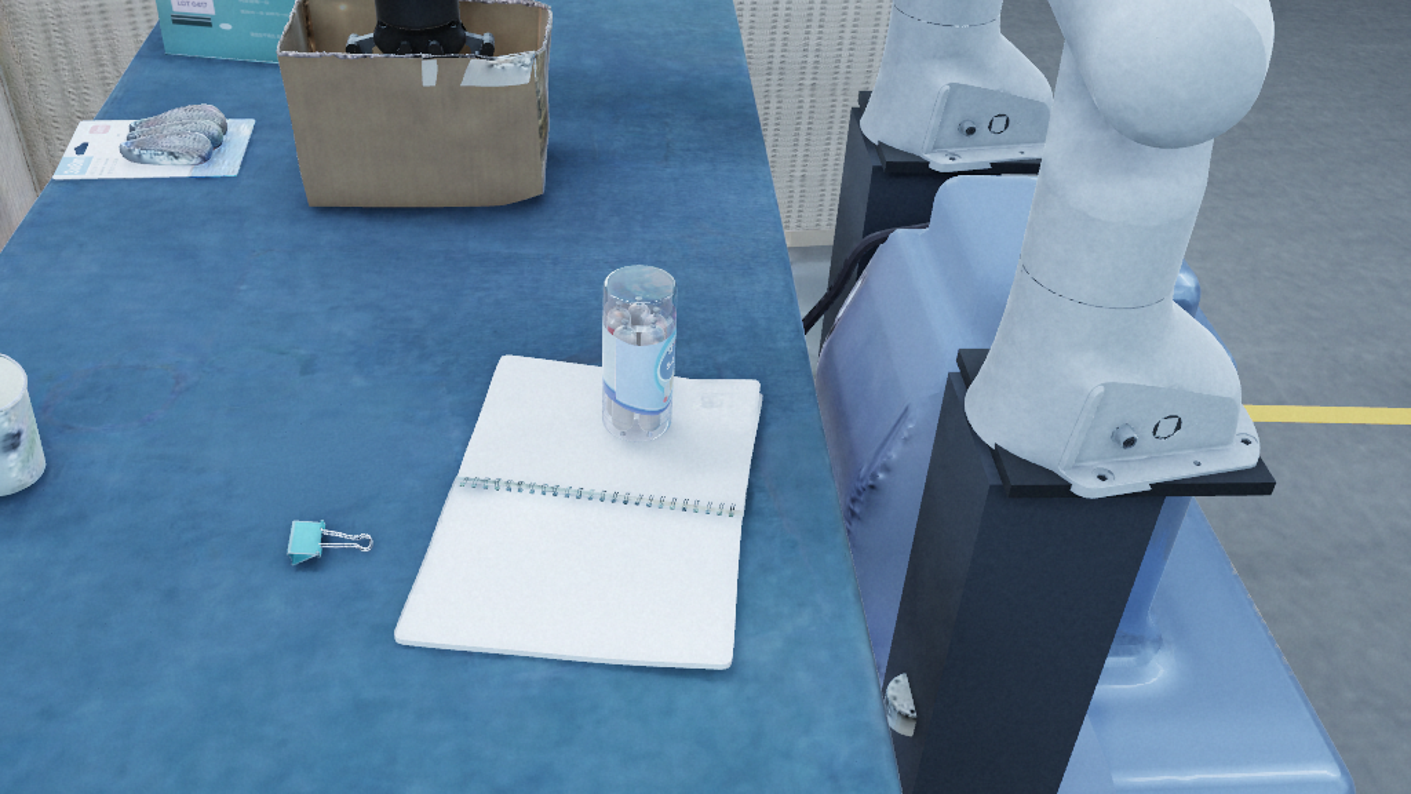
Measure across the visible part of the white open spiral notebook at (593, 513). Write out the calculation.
Real size ≈ 20.9 cm
Opposite edges: (446, 498), (741, 529)
Size in pixels = √((741 - 446)² + (529 - 498)²) = 297 px
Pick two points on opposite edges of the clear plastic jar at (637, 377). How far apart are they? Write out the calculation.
Real size ≈ 5.2 cm
Opposite edges: (602, 377), (673, 377)
Size in pixels = 673 - 602 = 71 px
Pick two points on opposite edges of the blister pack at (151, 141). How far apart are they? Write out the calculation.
Real size ≈ 17.4 cm
Opposite edges: (68, 143), (249, 140)
Size in pixels = √((249 - 68)² + (143 - 140)²) = 181 px
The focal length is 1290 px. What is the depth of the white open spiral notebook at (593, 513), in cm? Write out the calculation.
Depth = focal length × real size / size in pixels = 1290 × 20.9 / 297 = 90.8 cm
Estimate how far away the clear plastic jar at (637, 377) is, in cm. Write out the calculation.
Depth = focal length × real size / size in pixels = 1290 × 5.2 / 71 = 94.5 cm
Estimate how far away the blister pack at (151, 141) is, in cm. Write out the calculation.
Depth = focal length × real size / size in pixels = 1290 × 17.4 / 181 = 124.0 cm
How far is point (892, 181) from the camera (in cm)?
137.0
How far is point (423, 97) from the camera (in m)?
1.161
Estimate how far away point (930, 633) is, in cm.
113.3
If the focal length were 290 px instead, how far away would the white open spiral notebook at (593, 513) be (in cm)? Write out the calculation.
Depth = focal length × real size / size in pixels = 290 × 20.9 / 297 = 20.4 cm
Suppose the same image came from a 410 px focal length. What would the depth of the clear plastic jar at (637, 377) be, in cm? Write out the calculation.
Depth = focal length × real size / size in pixels = 410 × 5.2 / 71 = 30.0 cm
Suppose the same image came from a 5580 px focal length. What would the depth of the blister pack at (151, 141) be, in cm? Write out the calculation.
Depth = focal length × real size / size in pixels = 5580 × 17.4 / 181 = 536.4 cm
